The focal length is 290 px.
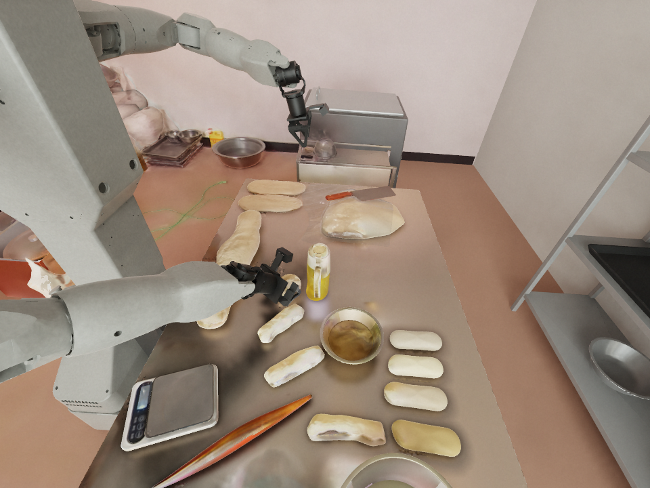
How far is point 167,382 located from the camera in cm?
66.0

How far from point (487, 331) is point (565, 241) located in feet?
2.178

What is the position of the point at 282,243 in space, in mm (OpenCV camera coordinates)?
(-147, -2, 1067)

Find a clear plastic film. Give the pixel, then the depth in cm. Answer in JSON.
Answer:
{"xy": [325, 217], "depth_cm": 112.7}

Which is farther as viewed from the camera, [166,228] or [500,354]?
[166,228]

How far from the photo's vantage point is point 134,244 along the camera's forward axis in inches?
35.50

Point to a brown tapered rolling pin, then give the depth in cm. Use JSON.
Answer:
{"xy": [248, 433], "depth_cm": 58.4}

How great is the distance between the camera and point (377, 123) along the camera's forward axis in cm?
171.8

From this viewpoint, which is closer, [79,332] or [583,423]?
[79,332]

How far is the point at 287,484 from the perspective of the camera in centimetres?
55.1

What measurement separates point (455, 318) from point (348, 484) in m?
0.523

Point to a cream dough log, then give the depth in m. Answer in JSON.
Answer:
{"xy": [409, 398], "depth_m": 0.640}

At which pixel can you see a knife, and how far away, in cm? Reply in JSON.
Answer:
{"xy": [385, 193], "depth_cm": 122.3}

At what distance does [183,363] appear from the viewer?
726 millimetres

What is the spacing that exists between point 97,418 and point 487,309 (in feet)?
6.783

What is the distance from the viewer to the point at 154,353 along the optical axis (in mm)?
745

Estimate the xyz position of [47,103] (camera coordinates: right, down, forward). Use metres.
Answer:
(-0.500, -0.256, 0.557)

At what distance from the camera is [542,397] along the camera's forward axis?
4.693ft

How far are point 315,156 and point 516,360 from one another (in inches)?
64.34

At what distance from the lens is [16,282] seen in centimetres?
175.1

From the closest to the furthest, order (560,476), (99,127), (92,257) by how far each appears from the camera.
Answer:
(99,127)
(92,257)
(560,476)
